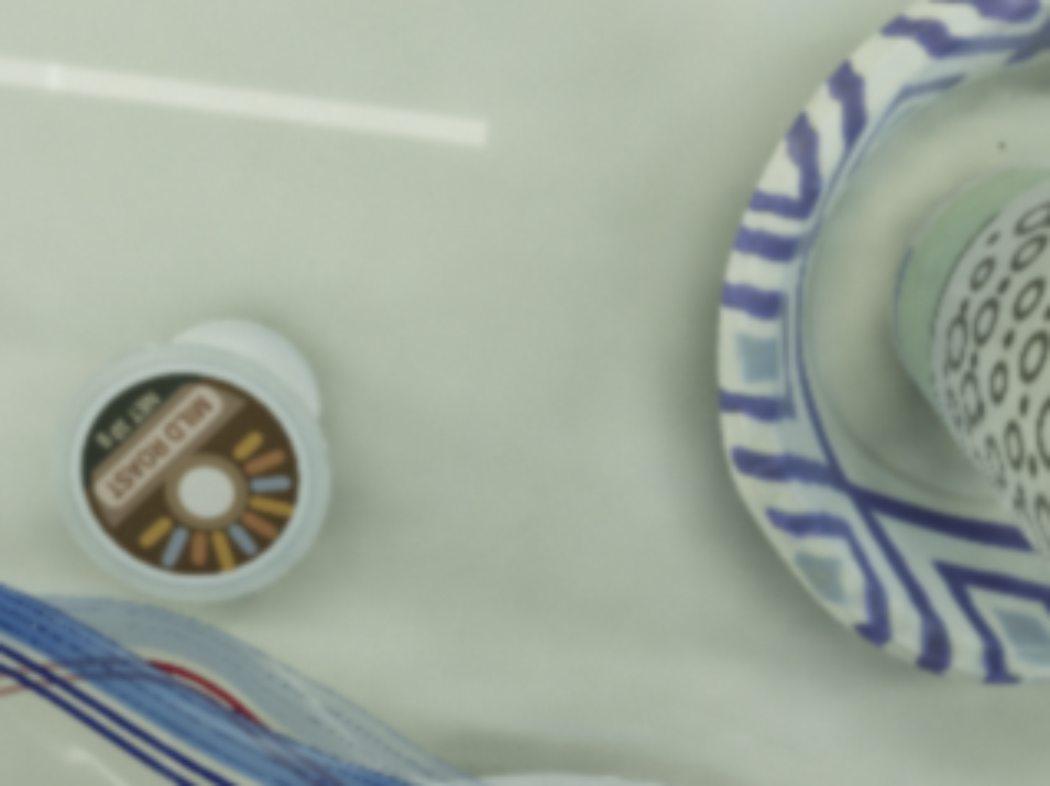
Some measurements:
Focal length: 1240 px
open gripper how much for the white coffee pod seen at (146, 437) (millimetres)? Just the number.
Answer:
51
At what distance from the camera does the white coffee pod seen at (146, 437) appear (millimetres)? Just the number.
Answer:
226
